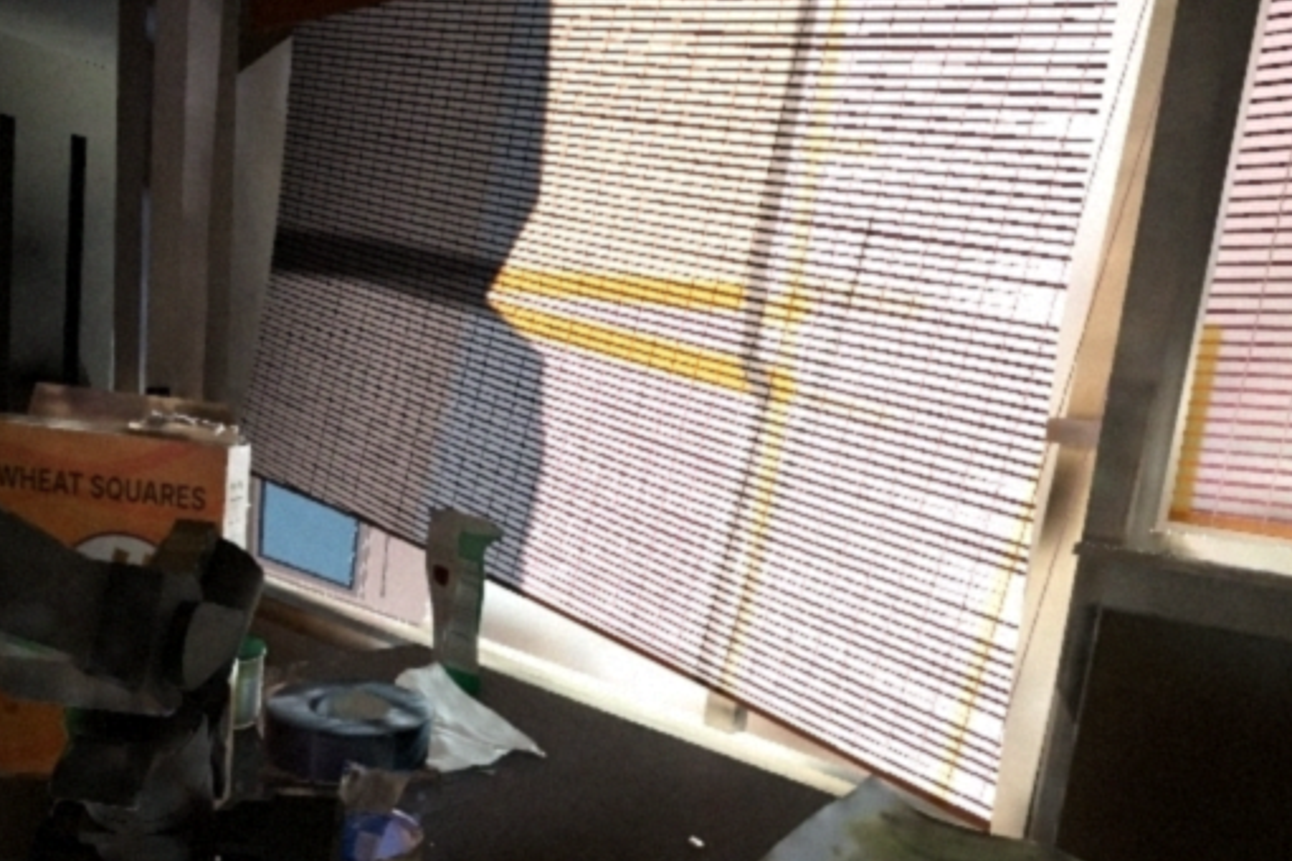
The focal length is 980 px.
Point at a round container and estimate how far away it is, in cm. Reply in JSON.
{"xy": [393, 738], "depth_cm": 86.2}
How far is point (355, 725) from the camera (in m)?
0.87
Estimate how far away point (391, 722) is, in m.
0.89
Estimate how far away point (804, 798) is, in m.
0.94
